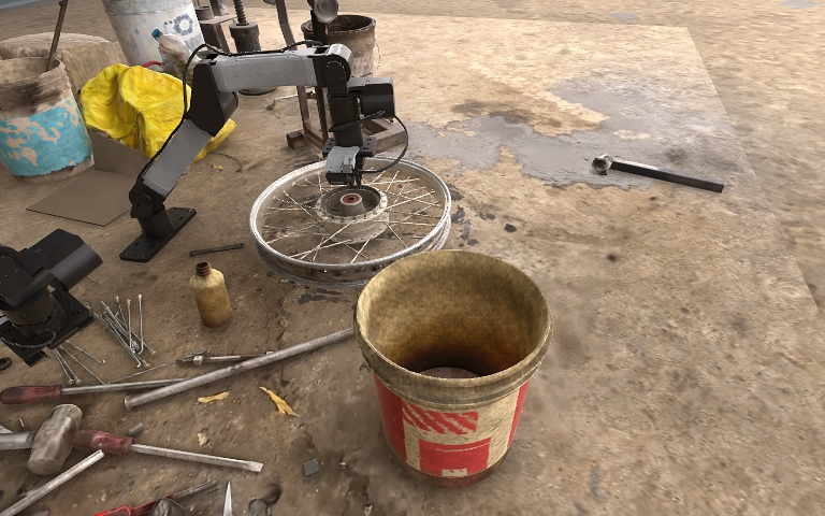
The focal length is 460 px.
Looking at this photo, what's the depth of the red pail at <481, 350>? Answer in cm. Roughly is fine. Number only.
67
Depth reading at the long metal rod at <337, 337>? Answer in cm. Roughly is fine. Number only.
77
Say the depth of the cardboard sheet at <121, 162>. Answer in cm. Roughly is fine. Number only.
129
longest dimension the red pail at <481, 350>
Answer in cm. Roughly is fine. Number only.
29
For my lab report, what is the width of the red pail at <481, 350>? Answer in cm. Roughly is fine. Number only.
20
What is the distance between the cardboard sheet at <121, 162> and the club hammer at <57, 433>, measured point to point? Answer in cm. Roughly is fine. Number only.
89
